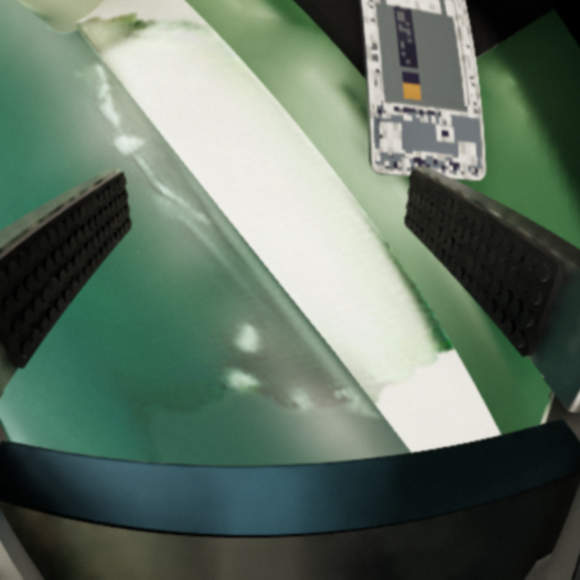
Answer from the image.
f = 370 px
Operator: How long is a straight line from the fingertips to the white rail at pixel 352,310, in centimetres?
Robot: roughly 9.3 centimetres
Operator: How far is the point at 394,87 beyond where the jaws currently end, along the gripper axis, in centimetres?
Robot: roughly 9.6 centimetres
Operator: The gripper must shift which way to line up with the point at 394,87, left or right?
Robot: right
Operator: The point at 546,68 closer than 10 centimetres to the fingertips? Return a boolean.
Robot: false
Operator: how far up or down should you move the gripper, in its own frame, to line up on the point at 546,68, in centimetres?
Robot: 8.3 centimetres up
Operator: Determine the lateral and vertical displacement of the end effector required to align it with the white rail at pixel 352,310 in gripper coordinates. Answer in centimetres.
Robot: 4.5 centimetres right, 7.6 centimetres down
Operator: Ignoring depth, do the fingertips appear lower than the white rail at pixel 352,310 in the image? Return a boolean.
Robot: false
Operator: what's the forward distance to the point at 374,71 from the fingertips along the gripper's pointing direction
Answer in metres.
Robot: roughly 0.096 metres
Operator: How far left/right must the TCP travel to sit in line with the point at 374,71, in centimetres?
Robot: 6.6 centimetres right
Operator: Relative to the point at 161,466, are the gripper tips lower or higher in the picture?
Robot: higher
